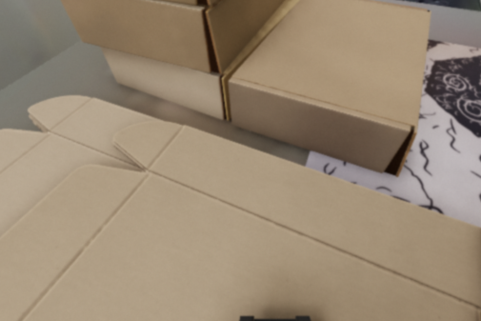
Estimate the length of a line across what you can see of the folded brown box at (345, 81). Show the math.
Physical size ≈ 12.4 cm
Endpoints: (241, 65), (421, 94)
Size in pixels = sqrt((421 - 241)^2 + (94 - 65)^2) = 182 px
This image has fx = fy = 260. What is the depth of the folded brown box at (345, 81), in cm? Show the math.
Depth = focal length * physical size / size in pixels = 260 * 12.4 / 182 = 17.7 cm
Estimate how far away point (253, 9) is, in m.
0.204
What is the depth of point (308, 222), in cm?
13.0
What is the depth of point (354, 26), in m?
0.226
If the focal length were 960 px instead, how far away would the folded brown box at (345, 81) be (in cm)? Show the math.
Depth = focal length * physical size / size in pixels = 960 * 12.4 / 182 = 65.4 cm
